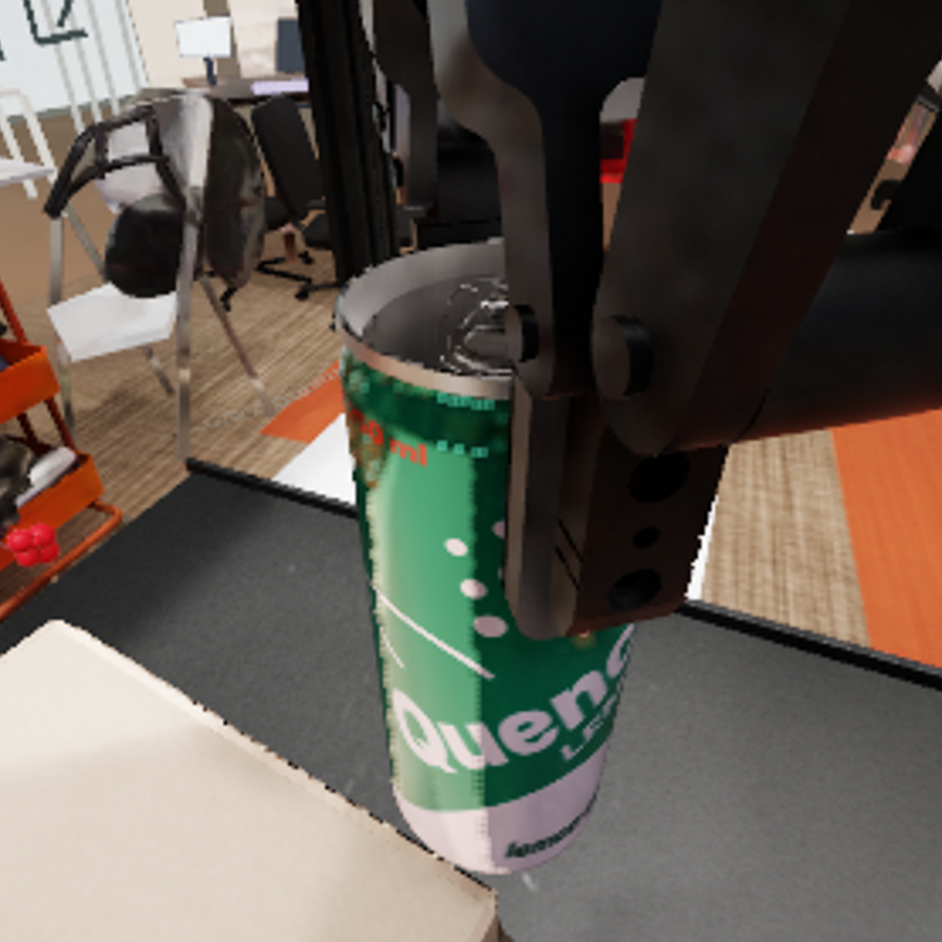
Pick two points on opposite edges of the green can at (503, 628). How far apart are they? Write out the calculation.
Physical span ≈ 12.9 cm
Edges: (453, 244), (535, 867)
Apparent span = √((535 − 453)² + (867 − 244)²) = 628 px
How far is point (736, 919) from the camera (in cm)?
23.5
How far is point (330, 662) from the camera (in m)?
0.334
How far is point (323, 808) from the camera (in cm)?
17.6
